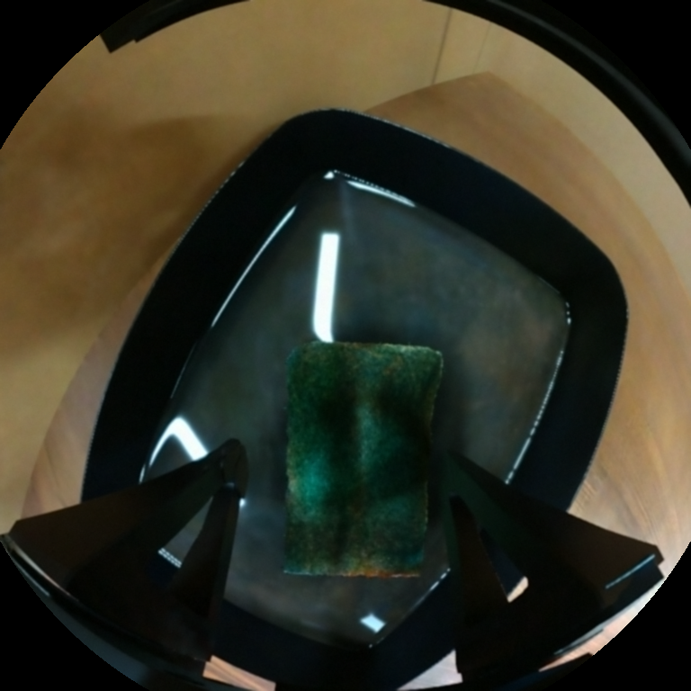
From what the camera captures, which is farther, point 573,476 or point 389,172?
point 389,172

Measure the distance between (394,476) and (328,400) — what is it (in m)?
0.038

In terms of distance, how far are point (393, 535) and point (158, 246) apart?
18.7cm

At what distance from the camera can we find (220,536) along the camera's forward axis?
6.3cm

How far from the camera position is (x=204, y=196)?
0.126 metres

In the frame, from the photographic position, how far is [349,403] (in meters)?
0.092

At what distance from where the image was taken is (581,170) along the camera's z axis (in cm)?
14.1

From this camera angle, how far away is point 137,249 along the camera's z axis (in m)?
0.115

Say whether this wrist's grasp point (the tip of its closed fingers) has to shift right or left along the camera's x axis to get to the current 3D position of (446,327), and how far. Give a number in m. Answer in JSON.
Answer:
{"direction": "right", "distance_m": 0.047}

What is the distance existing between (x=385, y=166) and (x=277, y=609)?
0.245m

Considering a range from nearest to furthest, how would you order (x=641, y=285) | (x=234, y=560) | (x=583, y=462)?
(x=583, y=462)
(x=234, y=560)
(x=641, y=285)

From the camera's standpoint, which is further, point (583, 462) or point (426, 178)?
point (426, 178)

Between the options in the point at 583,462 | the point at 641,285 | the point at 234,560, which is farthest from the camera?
the point at 641,285

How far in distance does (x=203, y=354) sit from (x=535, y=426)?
0.551ft

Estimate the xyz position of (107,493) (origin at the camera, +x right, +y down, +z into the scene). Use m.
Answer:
(-0.122, 0.076, 0.087)

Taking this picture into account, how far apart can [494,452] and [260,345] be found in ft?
0.398

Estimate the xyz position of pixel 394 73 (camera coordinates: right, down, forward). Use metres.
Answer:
(0.035, -0.195, 0.124)

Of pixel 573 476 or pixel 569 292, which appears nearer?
pixel 573 476

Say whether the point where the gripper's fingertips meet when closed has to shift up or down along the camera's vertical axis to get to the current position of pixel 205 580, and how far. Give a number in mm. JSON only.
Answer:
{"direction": "down", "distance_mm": 28}

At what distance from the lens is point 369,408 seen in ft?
0.306

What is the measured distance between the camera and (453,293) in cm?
12.1

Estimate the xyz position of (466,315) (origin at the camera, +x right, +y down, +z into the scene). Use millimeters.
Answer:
(57, -14, 120)

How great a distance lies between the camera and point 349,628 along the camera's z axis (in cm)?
9.6

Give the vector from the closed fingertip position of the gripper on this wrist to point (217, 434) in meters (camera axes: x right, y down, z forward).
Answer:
(-0.060, 0.000, 0.024)

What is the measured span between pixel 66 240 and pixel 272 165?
0.106 meters

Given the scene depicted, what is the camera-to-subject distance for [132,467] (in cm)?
10.2

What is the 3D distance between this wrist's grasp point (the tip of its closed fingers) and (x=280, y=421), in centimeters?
3.8
